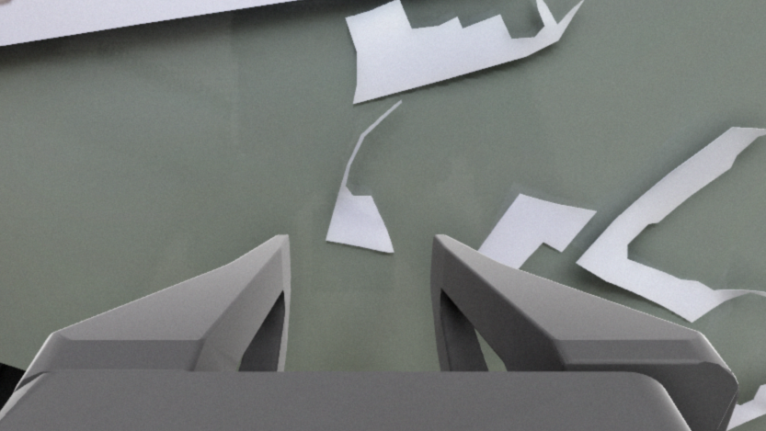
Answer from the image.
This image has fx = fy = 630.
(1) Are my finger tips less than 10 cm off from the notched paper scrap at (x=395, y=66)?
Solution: yes
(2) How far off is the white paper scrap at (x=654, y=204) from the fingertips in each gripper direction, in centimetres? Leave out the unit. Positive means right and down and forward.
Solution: +7.7, -0.4, +1.9
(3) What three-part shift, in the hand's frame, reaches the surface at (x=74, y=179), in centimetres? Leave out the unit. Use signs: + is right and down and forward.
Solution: -7.5, -1.0, +2.3
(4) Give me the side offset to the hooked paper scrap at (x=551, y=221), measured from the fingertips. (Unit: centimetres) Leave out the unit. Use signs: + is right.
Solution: +5.1
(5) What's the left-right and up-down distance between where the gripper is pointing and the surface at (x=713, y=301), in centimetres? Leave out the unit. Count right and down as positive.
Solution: +10.2, +2.8
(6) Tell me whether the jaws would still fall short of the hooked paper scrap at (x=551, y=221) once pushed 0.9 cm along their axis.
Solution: yes
